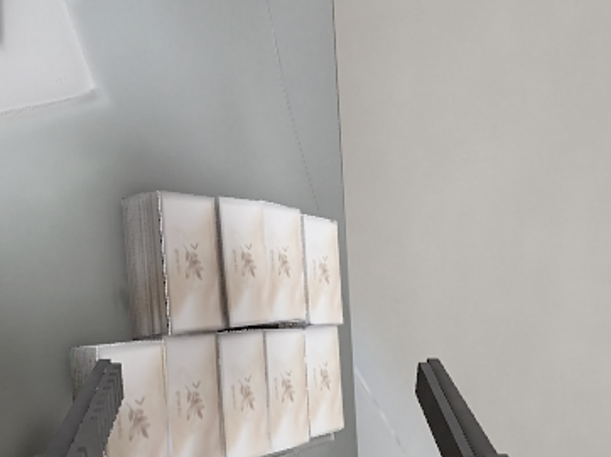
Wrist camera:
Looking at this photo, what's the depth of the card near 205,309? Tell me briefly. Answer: Around 17.3 in.
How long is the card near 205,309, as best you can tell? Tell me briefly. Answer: Maybe 3.5 in.
